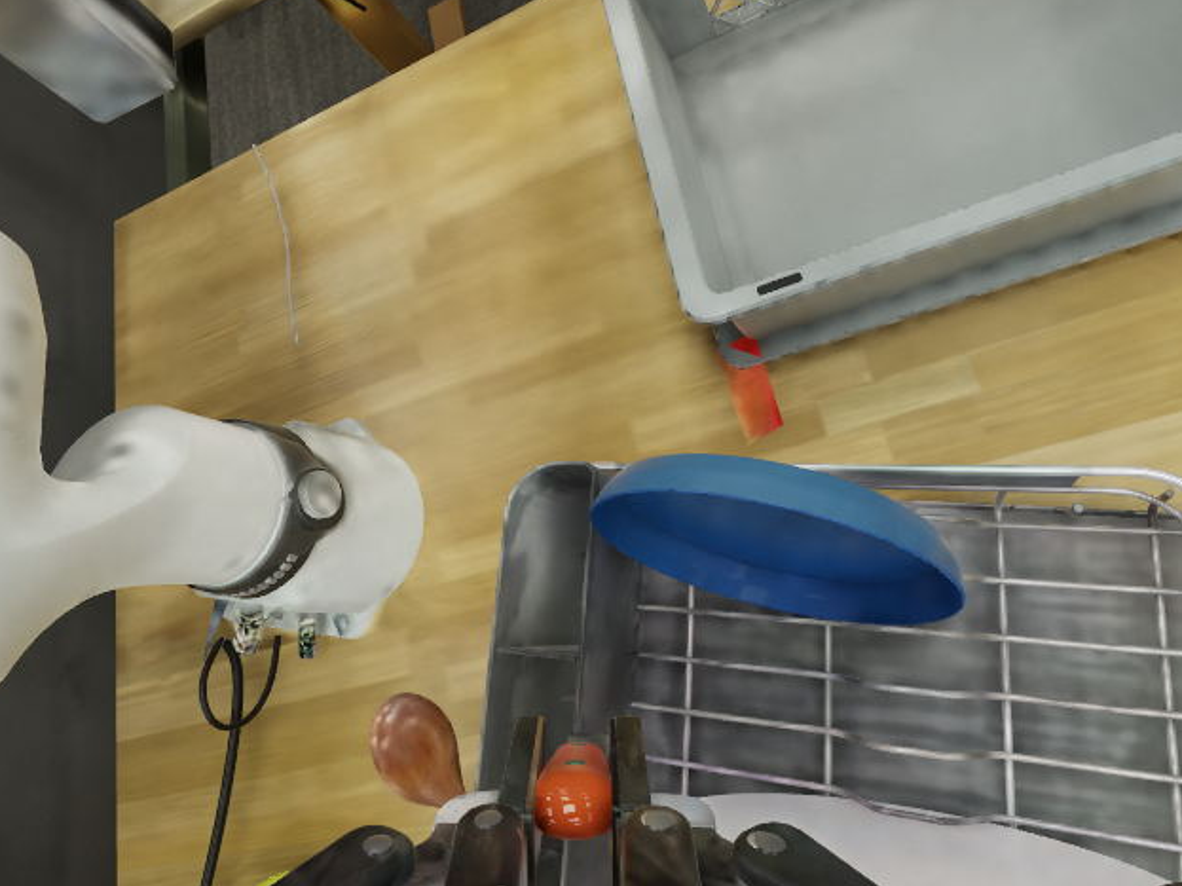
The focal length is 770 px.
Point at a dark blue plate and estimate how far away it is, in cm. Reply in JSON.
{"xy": [826, 554], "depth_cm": 41.4}
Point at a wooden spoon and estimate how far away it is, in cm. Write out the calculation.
Pixel: (406, 729)
Edge pixels: (403, 692), (425, 806)
Size in pixels = √((425 - 403)² + (806 - 692)²) = 116 px
Actual size ≈ 5.7 cm
Depth = focal length · actual size / size in pixels = 770 · 5.7 / 116 = 37.8 cm
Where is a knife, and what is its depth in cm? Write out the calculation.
Pixel: (566, 778)
Edge pixels: (536, 786), (610, 786)
Size in pixels = 610 - 536 = 74 px
Actual size ≈ 1.4 cm
Depth = focal length · actual size / size in pixels = 770 · 1.4 / 74 = 14.6 cm
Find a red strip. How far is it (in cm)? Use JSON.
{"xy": [761, 416], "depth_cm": 54.6}
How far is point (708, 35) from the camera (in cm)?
61.0
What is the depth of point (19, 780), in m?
0.73
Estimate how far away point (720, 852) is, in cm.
13.4
